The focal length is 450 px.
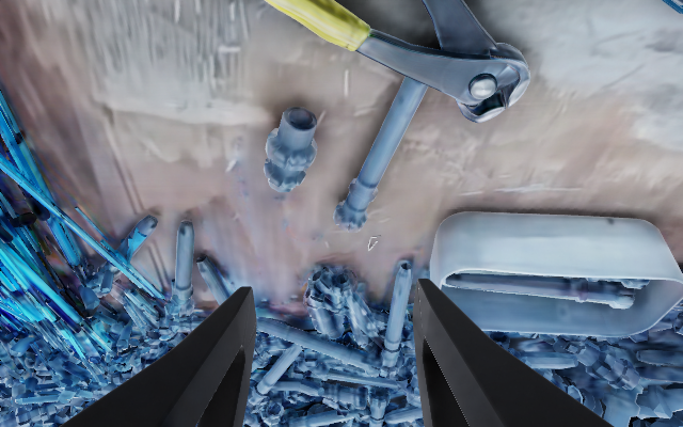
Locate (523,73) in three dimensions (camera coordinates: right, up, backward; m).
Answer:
(0.067, 0.052, -0.164)

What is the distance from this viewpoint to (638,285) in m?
0.23

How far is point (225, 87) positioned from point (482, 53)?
0.354 ft

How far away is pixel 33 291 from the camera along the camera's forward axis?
24.9cm

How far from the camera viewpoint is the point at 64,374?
0.35 meters

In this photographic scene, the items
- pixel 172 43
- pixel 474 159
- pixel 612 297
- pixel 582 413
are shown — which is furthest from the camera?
pixel 612 297

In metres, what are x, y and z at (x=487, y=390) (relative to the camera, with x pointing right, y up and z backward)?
(0.021, -0.025, -0.064)

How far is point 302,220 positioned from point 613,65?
6.57 inches

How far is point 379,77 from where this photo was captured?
0.613 feet

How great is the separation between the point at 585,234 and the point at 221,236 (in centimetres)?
20.5

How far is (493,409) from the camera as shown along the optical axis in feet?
0.20

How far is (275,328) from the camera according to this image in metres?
0.32

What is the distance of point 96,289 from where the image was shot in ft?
1.01

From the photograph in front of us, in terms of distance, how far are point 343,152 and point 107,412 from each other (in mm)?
170

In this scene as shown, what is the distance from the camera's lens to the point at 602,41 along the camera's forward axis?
168 mm

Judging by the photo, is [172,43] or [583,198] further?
[583,198]

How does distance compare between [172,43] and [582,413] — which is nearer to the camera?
[582,413]
